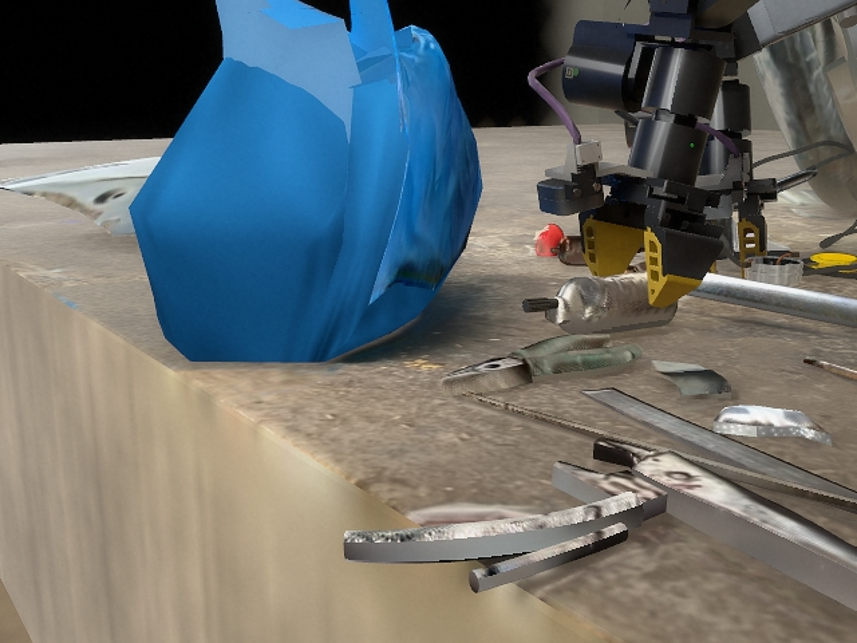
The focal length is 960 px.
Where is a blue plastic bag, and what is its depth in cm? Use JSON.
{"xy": [285, 169], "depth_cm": 69.5}
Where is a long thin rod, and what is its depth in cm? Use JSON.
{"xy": [837, 498], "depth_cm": 46.4}
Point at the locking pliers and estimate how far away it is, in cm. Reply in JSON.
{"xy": [788, 536], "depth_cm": 39.8}
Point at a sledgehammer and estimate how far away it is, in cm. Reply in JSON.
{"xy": [785, 299], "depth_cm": 82.5}
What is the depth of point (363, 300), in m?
0.693
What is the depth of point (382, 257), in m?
0.682
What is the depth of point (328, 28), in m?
0.674
